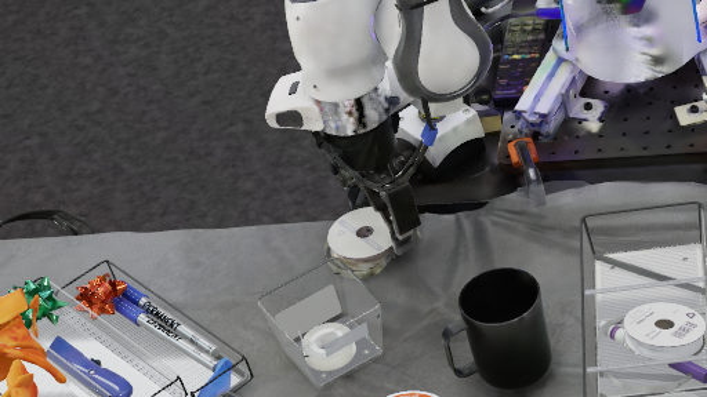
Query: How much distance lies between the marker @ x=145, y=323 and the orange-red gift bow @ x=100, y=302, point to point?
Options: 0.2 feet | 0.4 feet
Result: 0.2 feet
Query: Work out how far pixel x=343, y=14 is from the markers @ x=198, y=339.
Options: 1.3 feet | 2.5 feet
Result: 1.3 feet
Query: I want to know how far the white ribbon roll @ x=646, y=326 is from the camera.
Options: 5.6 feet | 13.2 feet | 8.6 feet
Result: 8.6 feet
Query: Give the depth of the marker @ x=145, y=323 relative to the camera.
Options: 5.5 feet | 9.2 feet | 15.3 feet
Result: 9.2 feet
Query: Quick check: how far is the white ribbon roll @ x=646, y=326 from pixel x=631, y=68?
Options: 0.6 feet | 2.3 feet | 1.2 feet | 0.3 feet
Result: 1.2 feet
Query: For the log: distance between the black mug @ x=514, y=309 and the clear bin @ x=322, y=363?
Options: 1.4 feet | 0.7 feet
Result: 0.7 feet
